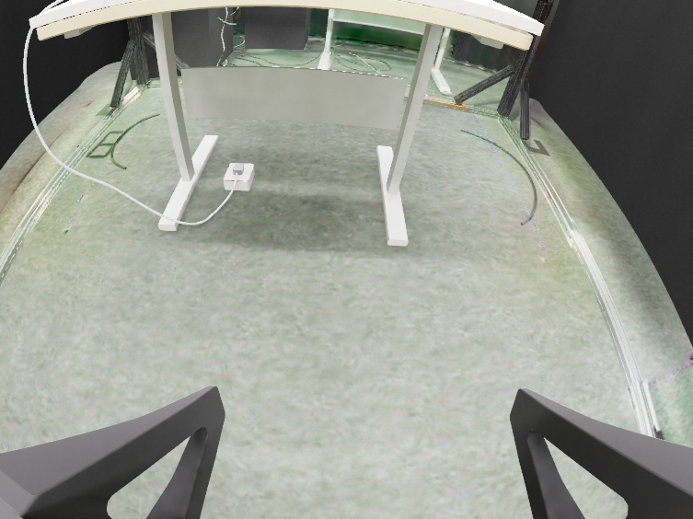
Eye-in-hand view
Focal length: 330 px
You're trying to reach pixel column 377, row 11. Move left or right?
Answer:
right
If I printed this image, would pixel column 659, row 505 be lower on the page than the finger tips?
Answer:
yes
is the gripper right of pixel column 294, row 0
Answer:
yes
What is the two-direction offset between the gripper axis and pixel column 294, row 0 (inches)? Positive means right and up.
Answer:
(-3.6, 10.9)
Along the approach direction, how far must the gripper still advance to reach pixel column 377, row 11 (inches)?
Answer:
13.4
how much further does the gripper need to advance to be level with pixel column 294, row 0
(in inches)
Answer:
12.8
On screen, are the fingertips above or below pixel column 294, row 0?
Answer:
below
